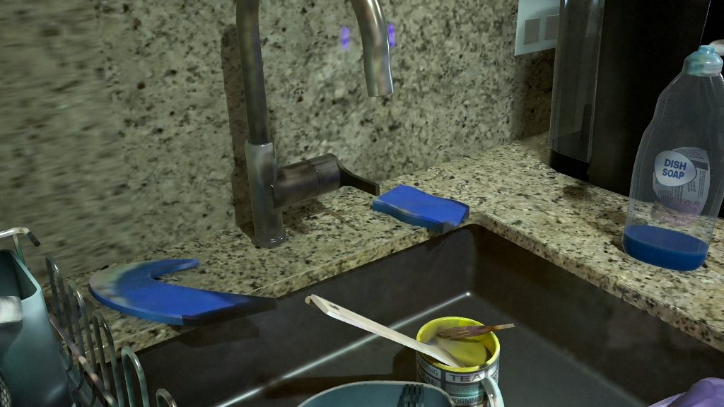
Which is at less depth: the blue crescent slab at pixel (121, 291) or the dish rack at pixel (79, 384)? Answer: The dish rack is the nearer one.
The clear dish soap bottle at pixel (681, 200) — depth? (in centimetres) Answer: The depth is 65.4 centimeters.
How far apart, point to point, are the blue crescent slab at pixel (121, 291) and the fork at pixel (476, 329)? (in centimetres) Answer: Roughly 38.4 centimeters in a straight line.
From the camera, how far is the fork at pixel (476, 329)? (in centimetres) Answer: Approximately 69.9 centimeters.
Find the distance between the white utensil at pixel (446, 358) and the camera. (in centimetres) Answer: It's about 66.2 centimeters away.
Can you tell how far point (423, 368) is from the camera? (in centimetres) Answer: Estimated at 67.7 centimeters.
